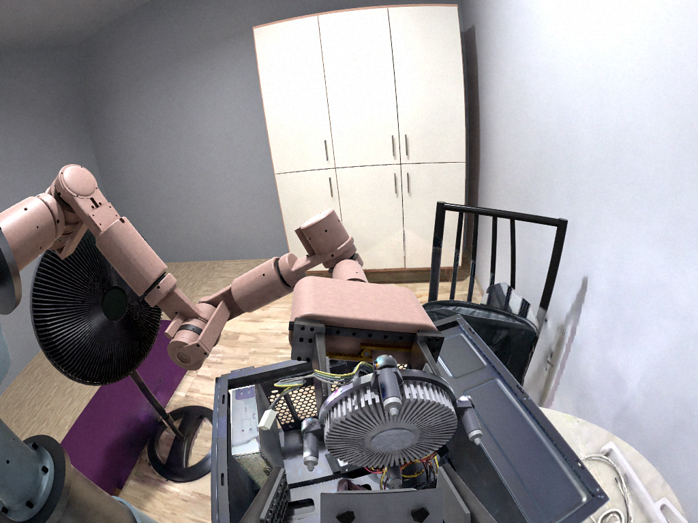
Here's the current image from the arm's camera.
Query: Check whether the distance from the camera to the black metal chair @ (x=555, y=259) is below 37 centimetres. Write 1 for yes and 0 for no.
Result: 0
Query: What's the z-distance of the large white bracket @ (x=616, y=453) from the camera? Reply in plain English.
Result: Seen from the camera, the large white bracket @ (x=616, y=453) lies at a depth of 36.8 centimetres.
Query: how far is it the thin looped cable @ (x=291, y=385) to pixel (x=164, y=299)
Reply in plain English.
Result: Straight-line distance, the thin looped cable @ (x=291, y=385) to pixel (x=164, y=299): 42.8 centimetres.
Query: Between the black metal chair @ (x=555, y=259) and pixel (x=172, y=313), how far is it? Reply in plain English.
Result: The distance of pixel (x=172, y=313) from the black metal chair @ (x=555, y=259) is about 93.4 centimetres.
Query: I'm wondering how far the large white bracket @ (x=616, y=453) is from pixel (x=363, y=374). Reply in plain English.
Result: Going straight from pixel (x=363, y=374) to the large white bracket @ (x=616, y=453) covers 52.6 centimetres.
Query: Please determine how far apart pixel (x=525, y=346) and pixel (x=555, y=254) are. Reply in plain English.
Result: The distance from pixel (x=525, y=346) to pixel (x=555, y=254) is 27.8 centimetres.
Query: What is the depth value of pixel (x=164, y=299)? Reply in plain English.
Result: From the viewpoint of this photo, pixel (x=164, y=299) is 49.2 centimetres away.
